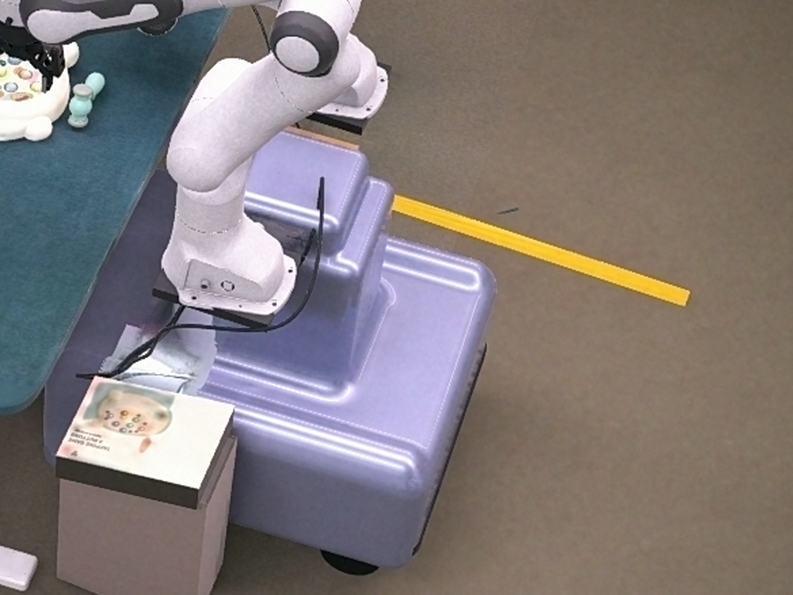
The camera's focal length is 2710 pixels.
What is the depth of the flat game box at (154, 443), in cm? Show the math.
Real size ≈ 25.9 cm
Endpoints: (71, 424), (217, 458)
Size in pixels = √((217 - 71)² + (458 - 424)²) = 150 px
Depth = focal length · real size / size in pixels = 2710 · 25.9 / 150 = 467.9 cm
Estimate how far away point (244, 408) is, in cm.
479.1
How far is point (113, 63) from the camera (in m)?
4.840
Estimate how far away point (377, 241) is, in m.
4.718
